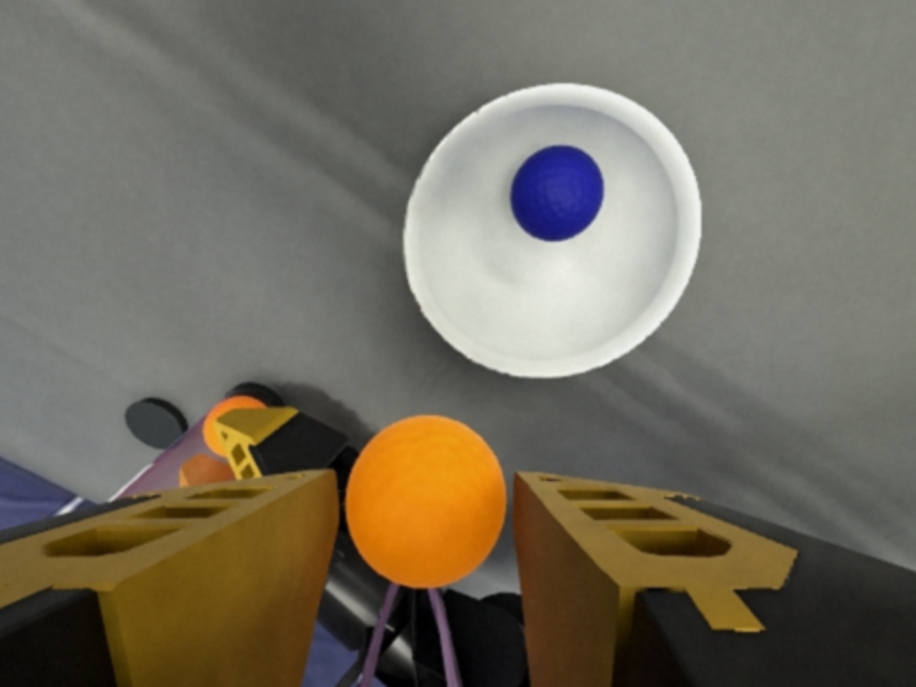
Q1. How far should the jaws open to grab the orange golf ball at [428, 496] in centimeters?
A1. ~3.6 centimetres

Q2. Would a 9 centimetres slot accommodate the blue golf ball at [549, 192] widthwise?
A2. yep

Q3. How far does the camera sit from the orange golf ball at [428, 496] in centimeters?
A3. ~7.9 centimetres

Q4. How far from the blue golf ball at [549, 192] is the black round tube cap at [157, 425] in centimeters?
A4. ~30.1 centimetres

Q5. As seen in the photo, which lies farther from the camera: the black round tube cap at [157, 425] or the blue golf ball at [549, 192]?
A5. the black round tube cap

